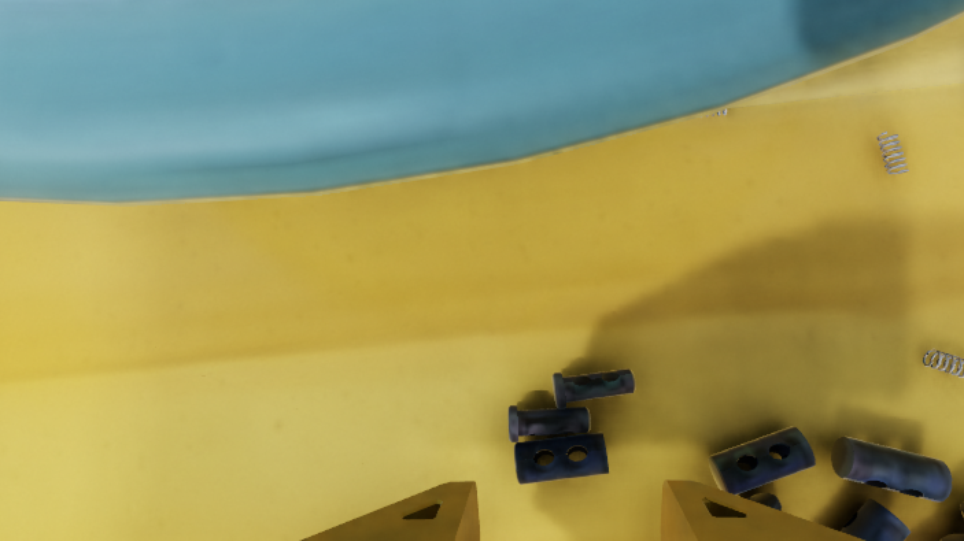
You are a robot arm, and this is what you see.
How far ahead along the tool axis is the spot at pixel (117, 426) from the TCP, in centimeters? 2.6
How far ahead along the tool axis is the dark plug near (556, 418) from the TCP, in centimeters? 2.1
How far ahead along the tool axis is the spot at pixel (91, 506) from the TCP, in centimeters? 1.7
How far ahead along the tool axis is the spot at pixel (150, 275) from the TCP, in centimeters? 4.3
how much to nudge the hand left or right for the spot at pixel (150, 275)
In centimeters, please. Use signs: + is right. -9.8
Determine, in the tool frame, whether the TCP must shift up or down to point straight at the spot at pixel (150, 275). up
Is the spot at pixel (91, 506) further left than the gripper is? Yes.
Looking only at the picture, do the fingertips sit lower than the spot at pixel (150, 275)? Yes.
